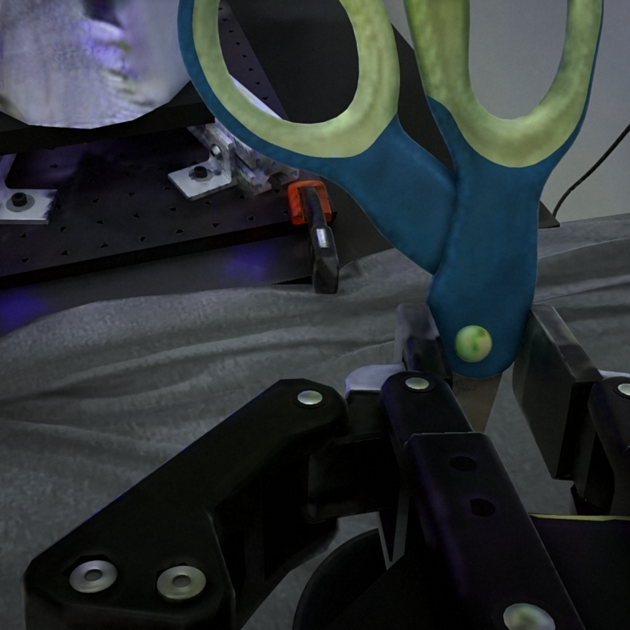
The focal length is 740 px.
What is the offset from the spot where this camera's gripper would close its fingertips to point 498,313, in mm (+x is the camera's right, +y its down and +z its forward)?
(4, -7, -8)

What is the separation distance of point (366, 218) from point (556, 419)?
1.346 feet

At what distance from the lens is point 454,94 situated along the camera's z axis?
5.81 inches

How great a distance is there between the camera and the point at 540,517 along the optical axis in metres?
0.10

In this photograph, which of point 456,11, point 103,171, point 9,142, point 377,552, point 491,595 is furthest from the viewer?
point 103,171

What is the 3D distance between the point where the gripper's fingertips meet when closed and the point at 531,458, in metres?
0.26

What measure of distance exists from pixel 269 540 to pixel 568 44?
0.11 meters

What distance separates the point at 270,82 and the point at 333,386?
35.2 centimetres

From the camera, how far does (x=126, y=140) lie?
58.4 centimetres

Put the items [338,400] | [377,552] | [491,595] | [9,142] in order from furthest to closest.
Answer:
[9,142]
[377,552]
[338,400]
[491,595]

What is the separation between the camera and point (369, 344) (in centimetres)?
45.7

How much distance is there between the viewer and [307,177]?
0.55 m

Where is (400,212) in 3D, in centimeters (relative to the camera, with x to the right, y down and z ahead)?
(1.8, -2.2, 15.7)

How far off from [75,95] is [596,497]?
44.8 cm

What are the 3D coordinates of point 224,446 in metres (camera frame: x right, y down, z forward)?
(-0.013, 0.019, 0.106)

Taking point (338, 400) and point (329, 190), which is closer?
point (338, 400)

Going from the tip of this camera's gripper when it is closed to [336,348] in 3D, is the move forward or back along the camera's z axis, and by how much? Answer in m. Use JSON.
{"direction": "forward", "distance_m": 0.278}

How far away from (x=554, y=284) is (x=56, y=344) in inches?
12.57

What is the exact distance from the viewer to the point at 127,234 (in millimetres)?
506

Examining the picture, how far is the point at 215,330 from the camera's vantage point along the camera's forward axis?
44.2cm

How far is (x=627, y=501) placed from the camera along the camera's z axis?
0.10 meters

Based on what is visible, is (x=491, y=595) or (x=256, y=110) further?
(x=256, y=110)

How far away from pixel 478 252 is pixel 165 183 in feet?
1.39

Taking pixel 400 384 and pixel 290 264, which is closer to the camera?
pixel 400 384

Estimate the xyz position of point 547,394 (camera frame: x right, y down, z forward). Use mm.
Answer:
(46, 16, 148)

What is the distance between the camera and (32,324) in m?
0.45

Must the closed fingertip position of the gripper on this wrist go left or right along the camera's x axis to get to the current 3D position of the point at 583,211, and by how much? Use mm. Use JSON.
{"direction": "right", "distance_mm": 406}
